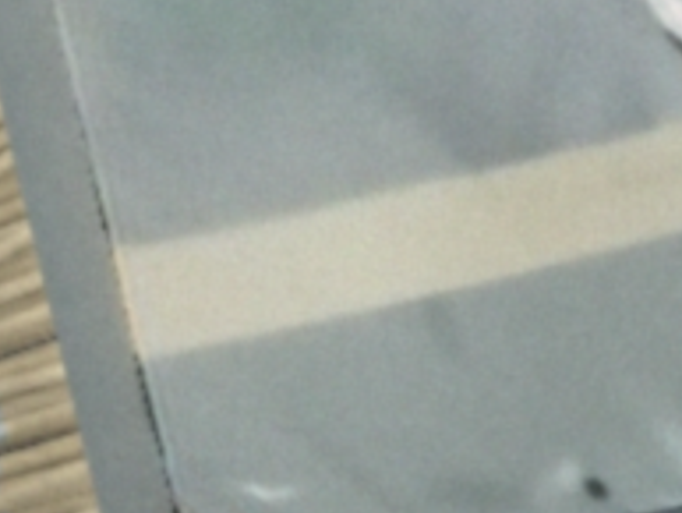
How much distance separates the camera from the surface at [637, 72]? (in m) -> 0.888 metres, roughly.
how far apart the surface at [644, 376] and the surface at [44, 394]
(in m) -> approx 0.401 metres
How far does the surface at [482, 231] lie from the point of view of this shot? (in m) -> Roughly 0.876 metres from the viewpoint.
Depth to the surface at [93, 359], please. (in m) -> The camera is 0.919 metres from the surface at [93, 359].
